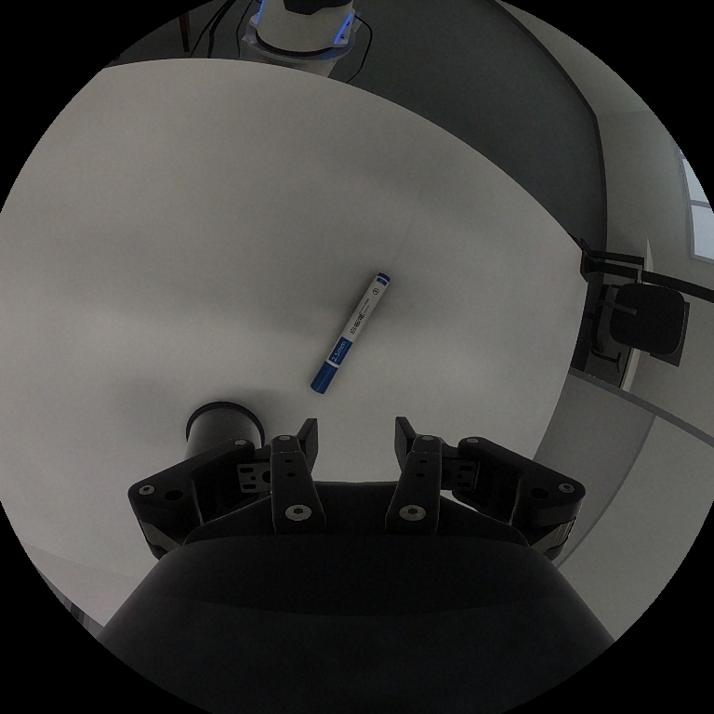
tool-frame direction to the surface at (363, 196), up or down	up
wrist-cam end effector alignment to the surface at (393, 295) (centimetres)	4.2 right and 10.4 up
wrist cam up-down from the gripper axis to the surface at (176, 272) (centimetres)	11.9 up
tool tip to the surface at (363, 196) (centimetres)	23.1
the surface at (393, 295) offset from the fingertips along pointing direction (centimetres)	14.6
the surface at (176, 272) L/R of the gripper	left
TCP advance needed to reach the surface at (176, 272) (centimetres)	5.3
